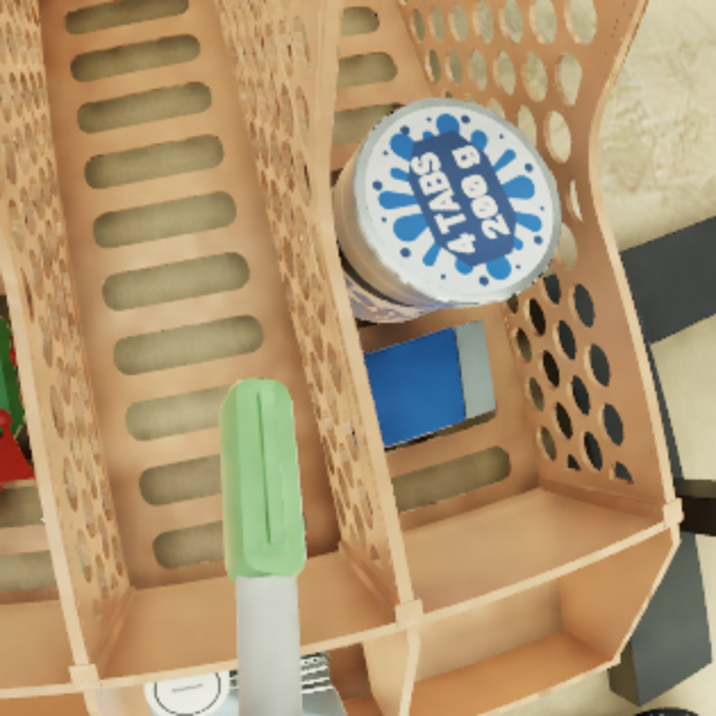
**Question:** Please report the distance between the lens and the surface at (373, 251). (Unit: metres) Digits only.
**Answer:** 0.176

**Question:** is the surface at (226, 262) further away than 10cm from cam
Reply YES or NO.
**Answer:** YES.

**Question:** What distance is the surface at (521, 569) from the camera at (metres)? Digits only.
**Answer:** 0.178

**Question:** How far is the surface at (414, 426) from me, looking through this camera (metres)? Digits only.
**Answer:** 0.230

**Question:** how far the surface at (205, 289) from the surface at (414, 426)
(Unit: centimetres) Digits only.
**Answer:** 9.3

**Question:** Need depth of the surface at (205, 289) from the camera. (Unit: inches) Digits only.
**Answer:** 9.9

